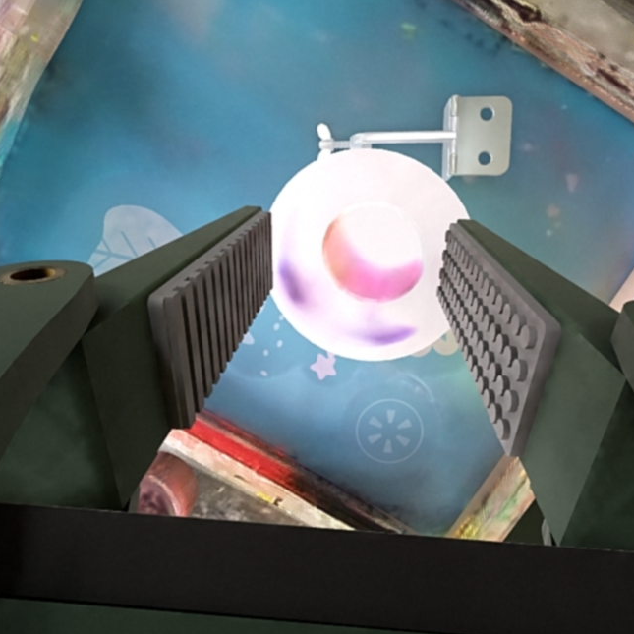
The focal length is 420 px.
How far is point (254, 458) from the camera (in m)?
0.356
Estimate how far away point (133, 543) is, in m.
0.022
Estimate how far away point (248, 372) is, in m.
0.371
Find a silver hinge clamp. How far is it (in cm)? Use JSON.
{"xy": [463, 131], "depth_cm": 31.4}
